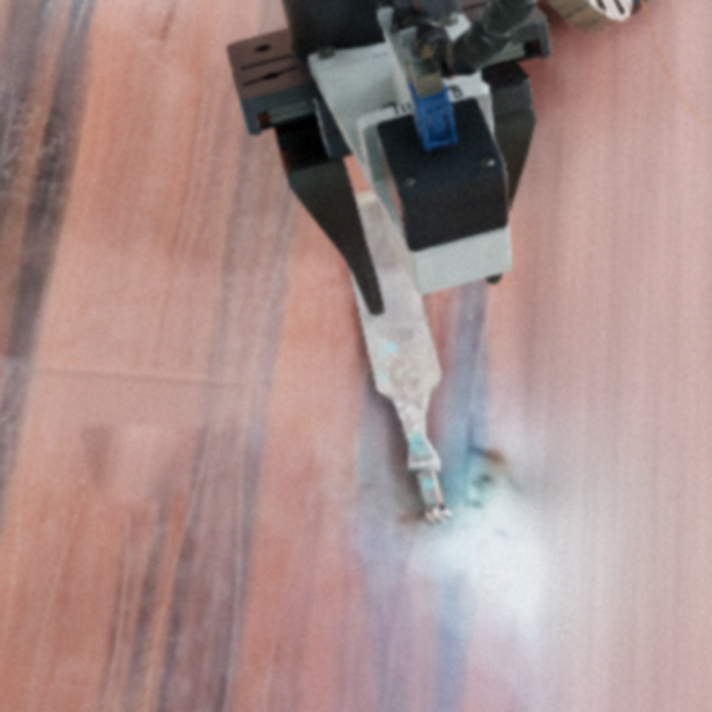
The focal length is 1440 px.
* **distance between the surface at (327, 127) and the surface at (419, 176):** 8.0 cm
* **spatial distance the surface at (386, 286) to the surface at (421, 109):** 22.8 cm
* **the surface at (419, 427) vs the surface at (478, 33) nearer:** the surface at (478, 33)
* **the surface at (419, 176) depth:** 38.8 cm
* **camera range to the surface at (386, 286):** 60.6 cm
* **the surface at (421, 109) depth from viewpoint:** 38.1 cm
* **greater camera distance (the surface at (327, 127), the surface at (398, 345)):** the surface at (398, 345)
